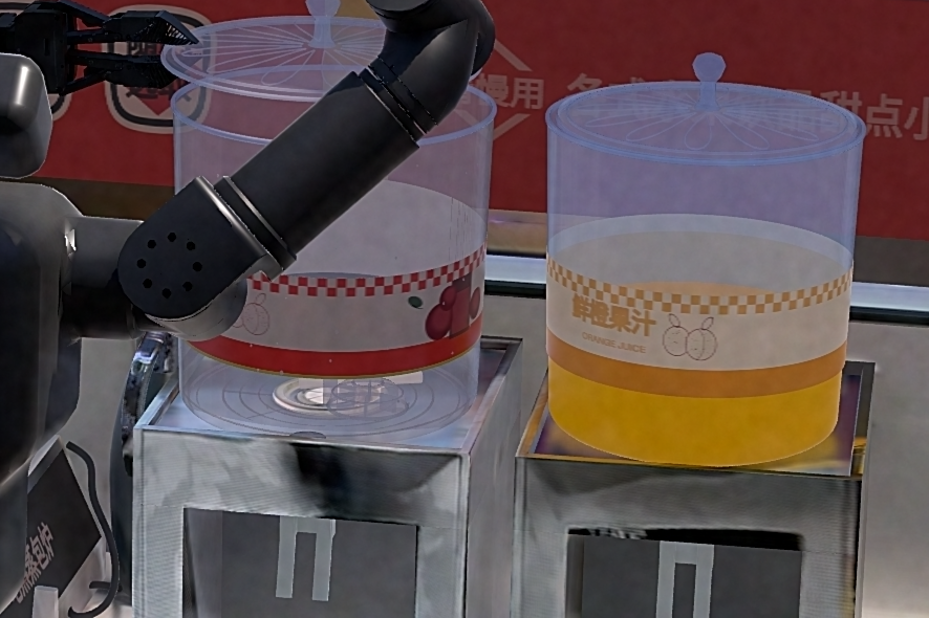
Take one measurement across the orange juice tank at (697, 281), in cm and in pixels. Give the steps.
True span: about 28.0 cm
Endpoints: (546, 273), (851, 291)
Span in pixels = sqrt((851 - 546)^2 + (291 - 273)^2) = 306 px
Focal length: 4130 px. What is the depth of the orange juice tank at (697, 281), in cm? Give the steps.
Depth = focal length * true span / span in pixels = 4130 * 28.0 / 306 = 377.9 cm
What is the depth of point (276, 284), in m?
3.758
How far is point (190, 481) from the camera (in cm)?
380.6
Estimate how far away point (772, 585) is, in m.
3.931
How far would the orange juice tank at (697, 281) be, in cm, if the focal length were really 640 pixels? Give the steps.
Depth = focal length * true span / span in pixels = 640 * 28.0 / 306 = 58.6 cm
